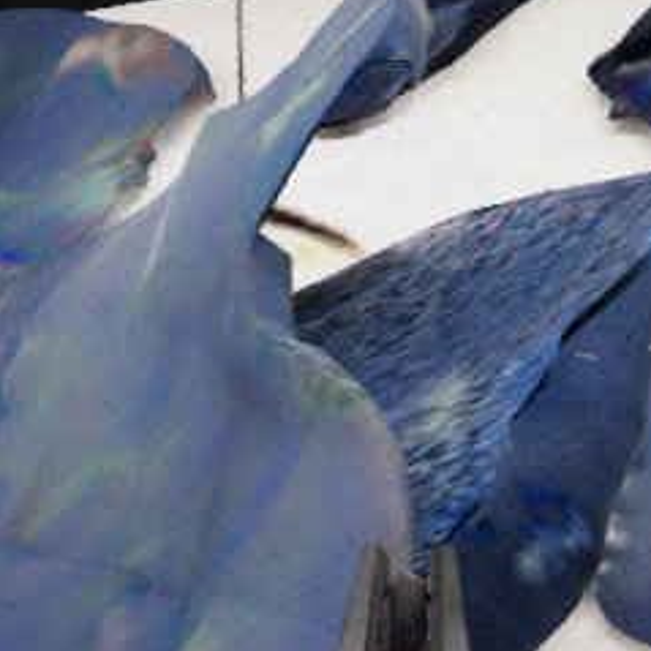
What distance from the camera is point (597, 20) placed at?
0.701 metres

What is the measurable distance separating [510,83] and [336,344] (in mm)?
546

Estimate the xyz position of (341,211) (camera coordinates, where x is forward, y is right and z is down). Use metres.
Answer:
(0.614, 0.036, -0.132)

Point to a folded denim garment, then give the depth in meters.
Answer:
[450, 314], 0.353 meters

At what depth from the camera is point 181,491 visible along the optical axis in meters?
0.214

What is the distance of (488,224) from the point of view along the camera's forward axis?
0.414m

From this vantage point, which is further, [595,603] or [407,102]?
[407,102]

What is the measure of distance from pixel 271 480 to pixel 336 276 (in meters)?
0.244

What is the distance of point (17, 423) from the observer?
32.2cm

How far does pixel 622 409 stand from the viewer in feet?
0.802

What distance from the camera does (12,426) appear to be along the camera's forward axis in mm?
325

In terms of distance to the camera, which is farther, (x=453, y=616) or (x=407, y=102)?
(x=407, y=102)

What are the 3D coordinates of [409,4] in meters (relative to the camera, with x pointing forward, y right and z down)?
(0.262, 0.052, -0.154)

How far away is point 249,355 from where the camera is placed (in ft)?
0.679

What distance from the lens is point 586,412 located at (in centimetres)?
23.5

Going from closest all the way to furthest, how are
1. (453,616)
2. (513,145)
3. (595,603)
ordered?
(453,616), (595,603), (513,145)

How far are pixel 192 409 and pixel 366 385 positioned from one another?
126 millimetres

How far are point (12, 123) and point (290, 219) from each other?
422mm
